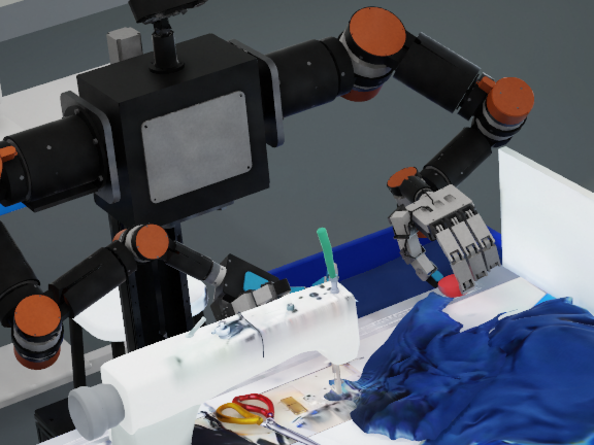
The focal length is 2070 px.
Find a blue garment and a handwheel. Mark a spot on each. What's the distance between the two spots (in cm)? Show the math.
Blue garment: pixel (440, 372), depth ≈ 377.3 cm
Handwheel: pixel (83, 406), depth ≈ 347.5 cm
Offset across the image ≈ 63.7 cm
Depth offset = 377.3 − 347.5 = 29.8 cm
Straight-line distance = √(offset across the image² + depth offset²) = √(63.7² + 29.8²) = 70.3 cm
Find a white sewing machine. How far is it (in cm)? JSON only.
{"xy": [328, 317], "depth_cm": 364.2}
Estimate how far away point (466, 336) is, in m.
3.867
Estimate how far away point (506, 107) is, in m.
4.062
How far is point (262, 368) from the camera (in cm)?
360.7
